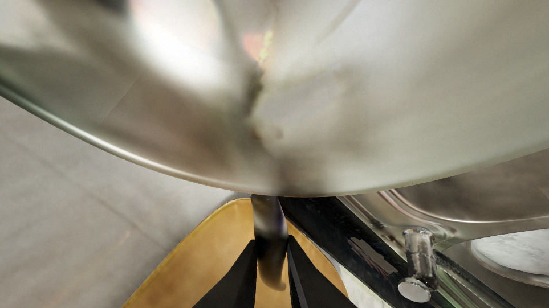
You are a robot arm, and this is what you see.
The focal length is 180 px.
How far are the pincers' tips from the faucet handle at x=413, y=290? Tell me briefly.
I'd put it at 30cm.
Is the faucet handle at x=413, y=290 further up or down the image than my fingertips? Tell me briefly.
The faucet handle at x=413, y=290 is further down in the image.
